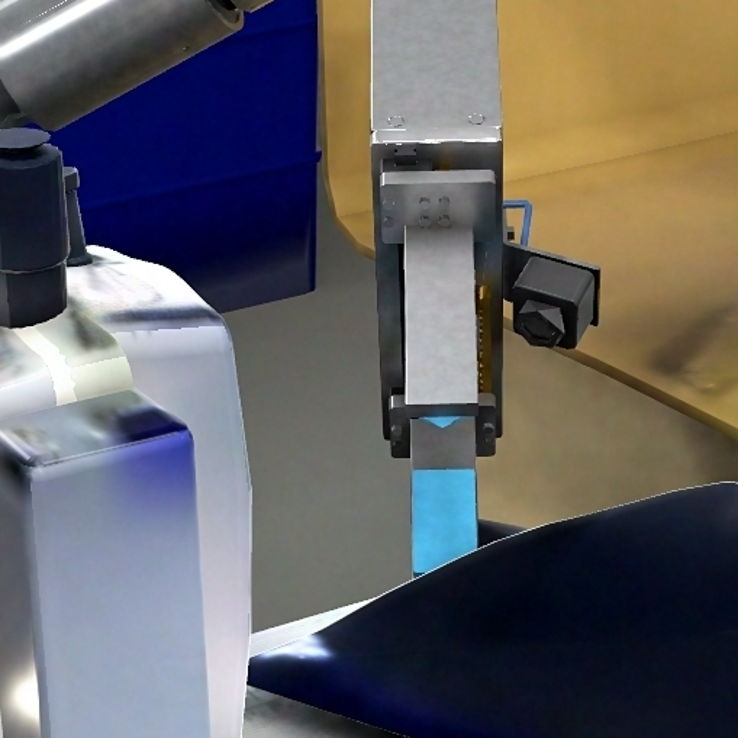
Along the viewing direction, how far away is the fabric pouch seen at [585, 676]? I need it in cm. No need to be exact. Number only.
88

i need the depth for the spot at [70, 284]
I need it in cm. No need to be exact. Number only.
63

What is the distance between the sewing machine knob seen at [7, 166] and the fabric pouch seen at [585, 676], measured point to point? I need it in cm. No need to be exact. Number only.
35

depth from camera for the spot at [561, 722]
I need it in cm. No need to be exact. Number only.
86

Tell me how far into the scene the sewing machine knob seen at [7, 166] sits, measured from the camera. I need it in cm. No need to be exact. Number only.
59

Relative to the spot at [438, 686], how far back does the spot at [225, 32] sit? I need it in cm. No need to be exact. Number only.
26

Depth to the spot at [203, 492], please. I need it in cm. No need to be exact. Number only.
63

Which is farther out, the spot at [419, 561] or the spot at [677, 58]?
spot at [677, 58]

